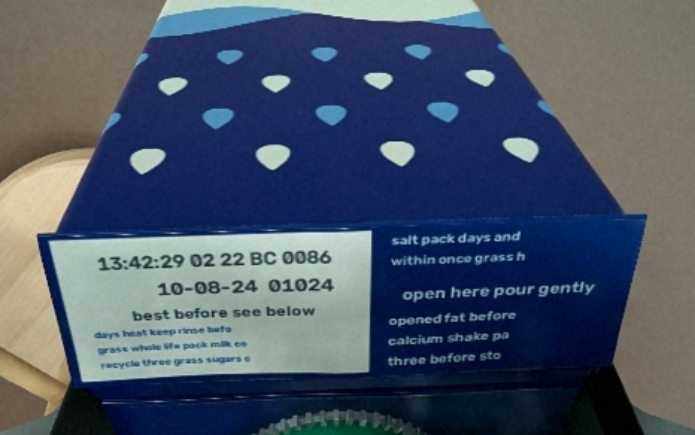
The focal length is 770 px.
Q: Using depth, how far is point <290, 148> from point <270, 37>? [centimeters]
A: around 5.2 centimeters
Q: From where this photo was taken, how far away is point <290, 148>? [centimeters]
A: around 11.6 centimeters
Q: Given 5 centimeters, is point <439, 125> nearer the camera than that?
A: no
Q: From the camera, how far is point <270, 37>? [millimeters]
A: around 160 millimeters
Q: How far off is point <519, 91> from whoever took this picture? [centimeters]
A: around 13.5 centimeters
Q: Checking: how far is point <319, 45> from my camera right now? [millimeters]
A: around 156 millimeters
